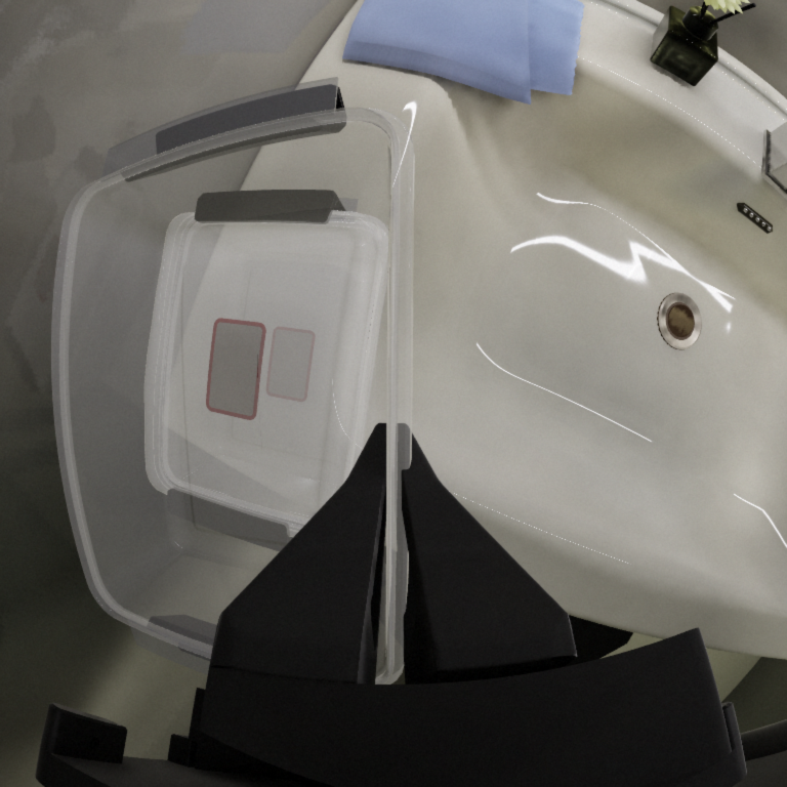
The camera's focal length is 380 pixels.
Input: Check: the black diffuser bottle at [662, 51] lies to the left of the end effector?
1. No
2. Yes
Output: 1
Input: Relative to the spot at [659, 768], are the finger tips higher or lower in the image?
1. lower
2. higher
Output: 2
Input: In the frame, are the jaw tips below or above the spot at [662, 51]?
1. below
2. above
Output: 1
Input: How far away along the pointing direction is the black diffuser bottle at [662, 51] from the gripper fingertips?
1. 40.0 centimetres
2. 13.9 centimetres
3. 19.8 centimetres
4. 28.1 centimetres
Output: 3
